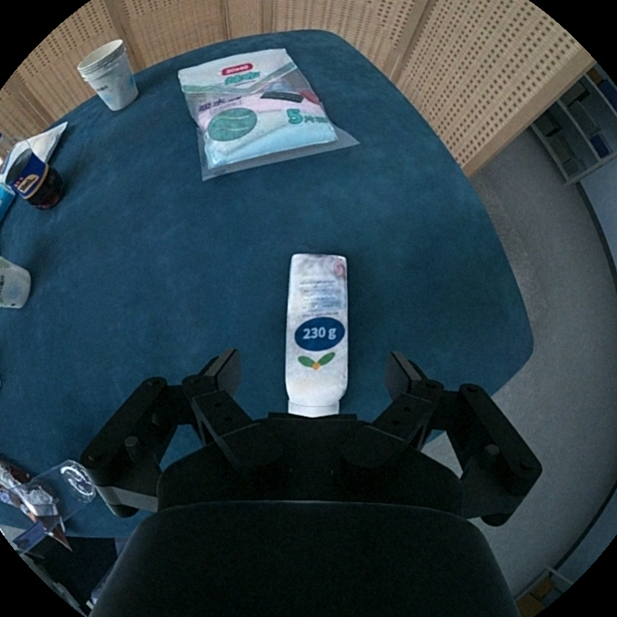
The white tube at (317, 370) lies at roughly 18.4cm from the camera.
The cola bottle at (44, 184) lies at roughly 18.5cm from the camera.
Pixel (455, 324) lies at roughly 24.9cm from the camera.
Pixel (468, 257) lies at roughly 26.2cm from the camera.
